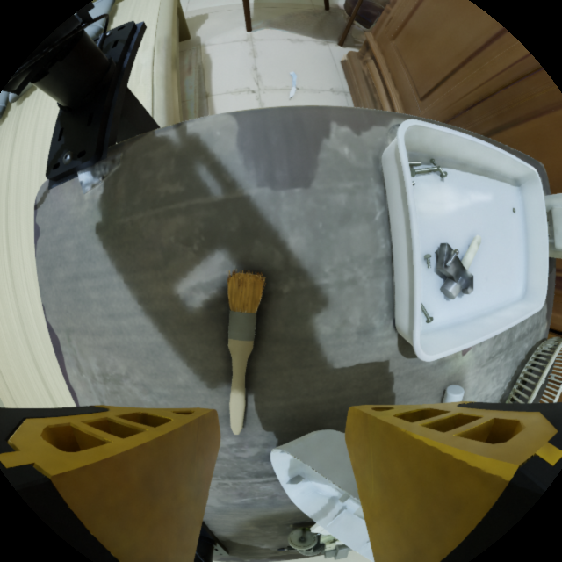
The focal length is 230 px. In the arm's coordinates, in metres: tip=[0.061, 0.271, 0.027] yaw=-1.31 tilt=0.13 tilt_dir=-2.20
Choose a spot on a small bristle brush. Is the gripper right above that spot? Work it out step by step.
Small bristle brush: at (251, 292)
Going straight down, the gripper lands at: (271, 332)
Gap right in the picture ≈ -0.013 m
Gap up in the picture ≈ 0.030 m
Picture right, in the arm's axes = (cos(yaw), sin(yaw)) = (cos(-1.31), sin(-1.31)) = (0.258, -0.966)
Picture up, in the arm's axes = (-sin(yaw), cos(yaw)) = (0.966, 0.258)
Move = gap right × picture right + gap up × picture up = -0.013 × (0.258, -0.966) + 0.030 × (0.966, 0.258) = (0.026, 0.020) m
Goal = tip + move = (0.061, 0.271) + (0.026, 0.020) = (0.087, 0.291) m
Distance to move = √(0.026² + 0.020²) = 0.033 m
Lined up (within 0.02 m)? 0.033 ≥ 0.02, so no
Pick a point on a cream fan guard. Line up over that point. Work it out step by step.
Cream fan guard: at (515, 393)
Going straight down, the gripper lands at: (271, 332)
Gap right in the picture ≈ 0.387 m
Gap up in the picture ≈ -0.151 m
Picture right, in the arm's axes = (cos(yaw), sin(yaw)) = (cos(-1.31), sin(-1.31)) = (0.258, -0.966)
Picture up, in the arm's axes = (-sin(yaw), cos(yaw)) = (0.966, 0.258)
Move = gap right × picture right + gap up × picture up = 0.387 × (0.258, -0.966) + (-0.151) × (0.966, 0.258) = (-0.046, -0.413) m
Goal = tip + move = (0.061, 0.271) + (-0.046, -0.413) = (0.015, -0.142) m
Distance to move = √((-0.046)² + (-0.413)²) = 0.416 m
Lined up already (within 0.02 m)? 0.416 ≥ 0.02, so no
